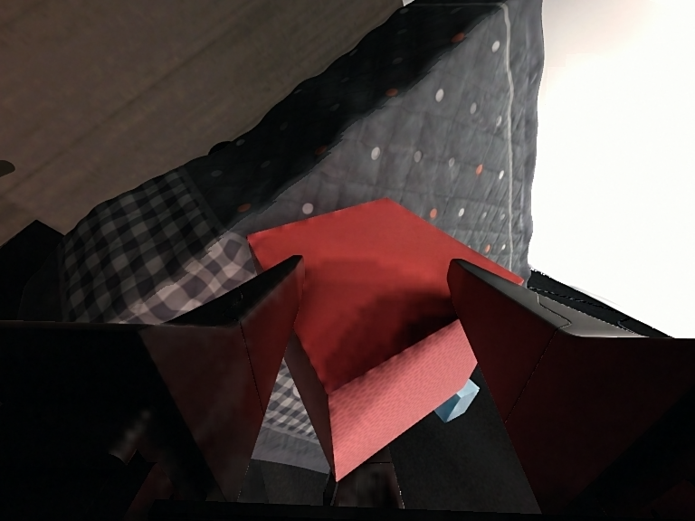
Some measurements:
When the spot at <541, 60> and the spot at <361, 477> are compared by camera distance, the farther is the spot at <541, 60>.
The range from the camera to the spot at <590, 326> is 2.2 in.
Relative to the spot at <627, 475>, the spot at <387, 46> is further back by 7.2 in.
